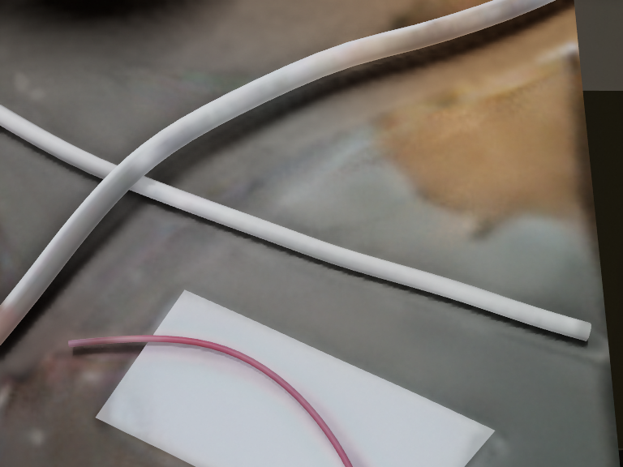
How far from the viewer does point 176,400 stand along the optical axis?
27.7 centimetres

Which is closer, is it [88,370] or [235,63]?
[88,370]

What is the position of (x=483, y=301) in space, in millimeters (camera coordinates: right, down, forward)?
(46, 18, 283)

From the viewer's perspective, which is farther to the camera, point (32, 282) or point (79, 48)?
point (79, 48)

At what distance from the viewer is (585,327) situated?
0.282 m

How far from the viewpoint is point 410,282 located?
0.284 m

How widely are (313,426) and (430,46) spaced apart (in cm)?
11.4

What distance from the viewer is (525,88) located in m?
0.305

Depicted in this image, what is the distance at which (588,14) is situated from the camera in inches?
57.16

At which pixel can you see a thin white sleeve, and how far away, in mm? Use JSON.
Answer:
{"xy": [427, 285], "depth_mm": 284}

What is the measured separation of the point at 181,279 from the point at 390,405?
0.066 meters

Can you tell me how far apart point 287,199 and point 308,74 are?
35mm

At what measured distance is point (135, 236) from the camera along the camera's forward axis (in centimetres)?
29.0

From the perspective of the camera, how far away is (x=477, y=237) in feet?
0.962

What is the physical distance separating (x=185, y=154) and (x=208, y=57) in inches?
1.17

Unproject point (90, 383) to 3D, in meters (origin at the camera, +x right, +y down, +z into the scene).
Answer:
(-0.058, 0.040, 0.280)

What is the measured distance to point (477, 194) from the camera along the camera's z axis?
0.973 ft

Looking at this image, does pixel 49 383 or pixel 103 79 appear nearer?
pixel 49 383
